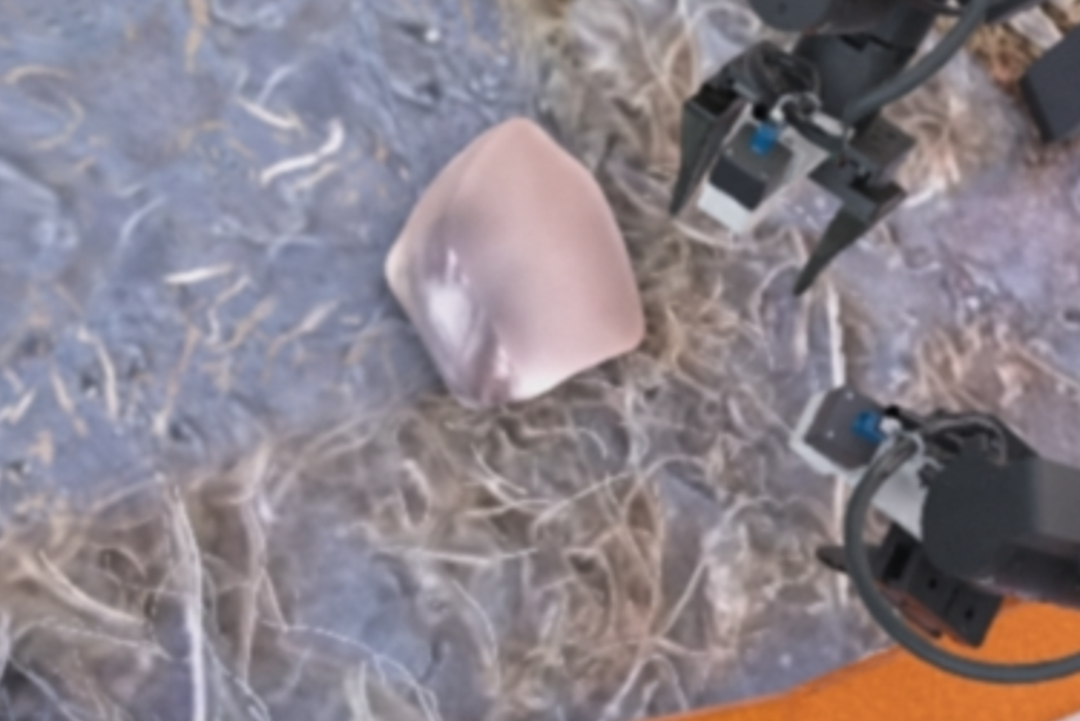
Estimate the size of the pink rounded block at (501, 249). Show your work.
Actual span: about 14.6 cm
Edges: (456, 158), (565, 377)
Apparent span = sqrt((565 - 456)^2 + (377 - 158)^2) = 245 px
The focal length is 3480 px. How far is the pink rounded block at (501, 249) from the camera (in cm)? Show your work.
Depth = focal length * actual span / apparent span = 3480 * 14.6 / 245 = 207.4 cm
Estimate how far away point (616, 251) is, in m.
2.009
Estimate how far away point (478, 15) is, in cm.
209.6
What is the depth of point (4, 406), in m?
1.886
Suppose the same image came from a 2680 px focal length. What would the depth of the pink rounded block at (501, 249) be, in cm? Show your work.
Depth = focal length * actual span / apparent span = 2680 * 14.6 / 245 = 159.7 cm
